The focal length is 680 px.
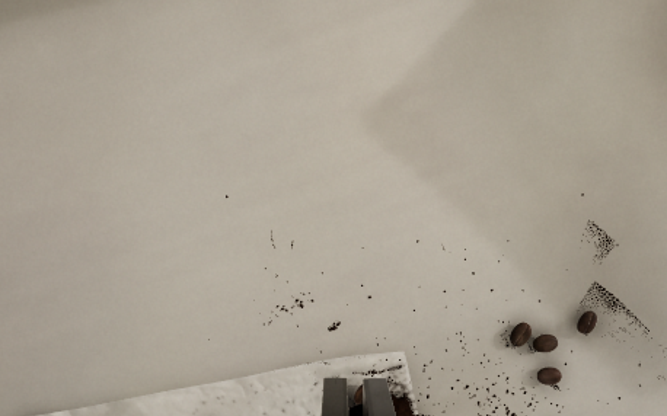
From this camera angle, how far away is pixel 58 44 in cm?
29.4

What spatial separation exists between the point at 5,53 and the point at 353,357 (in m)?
0.200

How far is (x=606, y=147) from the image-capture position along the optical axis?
296mm

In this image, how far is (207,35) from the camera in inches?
11.56

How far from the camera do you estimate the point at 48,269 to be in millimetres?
301

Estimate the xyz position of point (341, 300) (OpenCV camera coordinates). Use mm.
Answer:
(4, 41, 301)

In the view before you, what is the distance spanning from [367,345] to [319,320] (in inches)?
0.94

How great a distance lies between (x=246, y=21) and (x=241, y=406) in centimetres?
16.8

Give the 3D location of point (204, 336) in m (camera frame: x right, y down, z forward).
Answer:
(-0.057, 0.057, 0.303)

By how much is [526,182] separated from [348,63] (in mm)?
93

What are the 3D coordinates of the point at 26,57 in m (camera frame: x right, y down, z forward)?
(-0.131, -0.065, 0.295)

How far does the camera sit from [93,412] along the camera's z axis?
0.994 feet

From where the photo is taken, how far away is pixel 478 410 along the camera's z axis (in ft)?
0.998

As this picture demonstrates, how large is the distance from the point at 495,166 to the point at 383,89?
5.9cm

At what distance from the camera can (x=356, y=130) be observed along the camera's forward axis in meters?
0.296

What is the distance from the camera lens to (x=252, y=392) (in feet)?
0.992

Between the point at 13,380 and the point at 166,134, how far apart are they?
12.9cm

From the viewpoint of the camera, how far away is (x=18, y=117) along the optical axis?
0.972 ft
